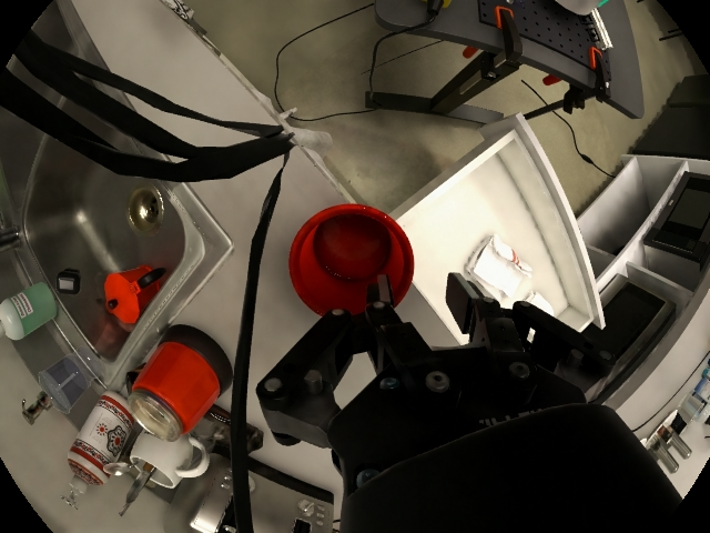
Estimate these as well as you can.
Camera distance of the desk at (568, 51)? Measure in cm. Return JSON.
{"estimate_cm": 27.1}
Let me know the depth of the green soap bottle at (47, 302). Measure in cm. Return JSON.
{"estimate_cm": 27.9}
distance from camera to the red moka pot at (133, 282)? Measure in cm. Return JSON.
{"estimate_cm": 38.5}
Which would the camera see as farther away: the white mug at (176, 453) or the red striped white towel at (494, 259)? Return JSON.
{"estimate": "red striped white towel"}
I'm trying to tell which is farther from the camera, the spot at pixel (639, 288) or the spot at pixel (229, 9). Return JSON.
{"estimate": "spot at pixel (229, 9)"}
